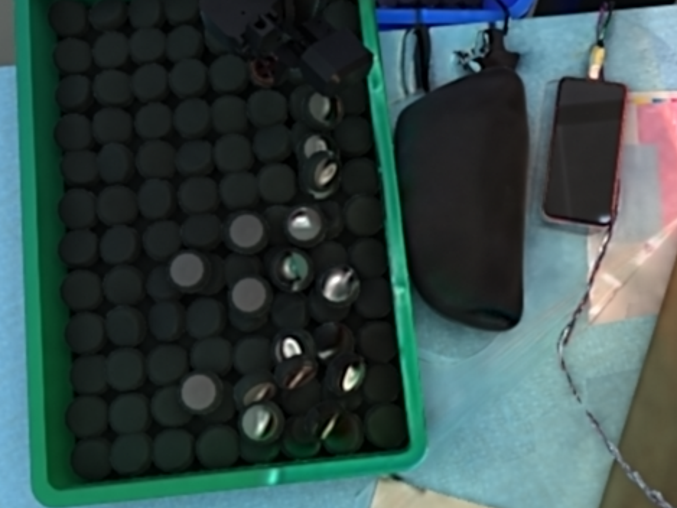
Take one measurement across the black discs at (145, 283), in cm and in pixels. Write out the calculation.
Physical span ≈ 17.2 cm
Edges: (60, 294), (224, 273)
Span in pixels = √((224 − 60)² + (294 − 273)²) = 165 px
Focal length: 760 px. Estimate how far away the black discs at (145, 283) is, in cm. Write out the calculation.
Depth = focal length × physical span ÷ span in pixels = 760 × 17.2 ÷ 165 = 79.2 cm
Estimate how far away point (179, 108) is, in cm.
82.3
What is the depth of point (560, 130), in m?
0.81
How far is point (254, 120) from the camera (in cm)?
80.9
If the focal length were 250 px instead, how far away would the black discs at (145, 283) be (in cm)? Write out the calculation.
Depth = focal length × physical span ÷ span in pixels = 250 × 17.2 ÷ 165 = 26.1 cm
